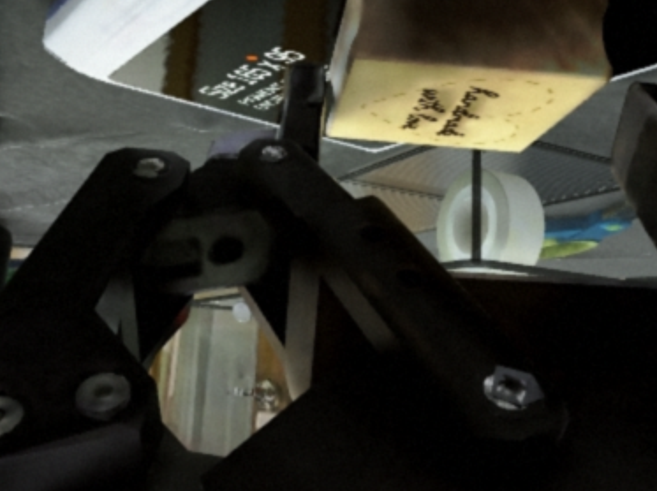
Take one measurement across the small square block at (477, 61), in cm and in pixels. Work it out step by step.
Actual size ≈ 5.8 cm
Endpoints: (335, 50), (612, 72)
Size in the image = √((612 − 335)² + (72 − 50)²) = 278 px
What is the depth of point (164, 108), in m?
0.296
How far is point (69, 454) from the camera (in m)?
0.070
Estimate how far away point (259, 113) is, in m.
0.239
